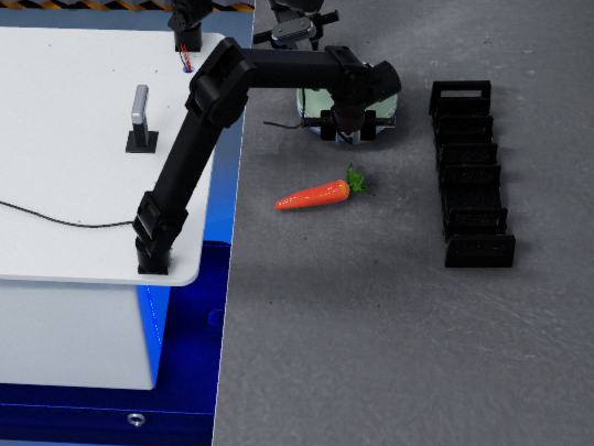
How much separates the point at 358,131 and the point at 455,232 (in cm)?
26.0

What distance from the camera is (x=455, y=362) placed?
1.917 meters

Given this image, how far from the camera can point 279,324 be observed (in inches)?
77.71

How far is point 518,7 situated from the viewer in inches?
99.39

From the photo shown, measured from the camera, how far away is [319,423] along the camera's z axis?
1844 millimetres

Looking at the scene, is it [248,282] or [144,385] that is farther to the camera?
[144,385]

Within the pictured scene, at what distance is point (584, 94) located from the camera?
2340mm

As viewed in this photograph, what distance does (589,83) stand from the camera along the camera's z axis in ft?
7.746

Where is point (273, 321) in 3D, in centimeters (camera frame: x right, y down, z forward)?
(-4.0, 17.0, 197.9)

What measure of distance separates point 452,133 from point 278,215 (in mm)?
385

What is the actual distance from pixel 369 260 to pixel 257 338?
0.262 m

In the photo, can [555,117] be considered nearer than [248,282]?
No

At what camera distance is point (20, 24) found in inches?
145.84

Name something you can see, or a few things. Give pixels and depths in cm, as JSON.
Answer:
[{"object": "black plate rack", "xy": [474, 207], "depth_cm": 212.6}, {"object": "carrot", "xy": [319, 197], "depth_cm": 212.9}]

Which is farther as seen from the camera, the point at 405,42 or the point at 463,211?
the point at 405,42

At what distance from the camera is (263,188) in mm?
2182

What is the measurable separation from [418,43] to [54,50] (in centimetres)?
78.1

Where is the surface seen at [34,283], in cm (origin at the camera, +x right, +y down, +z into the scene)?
(-53.1, 12.3, 229.8)
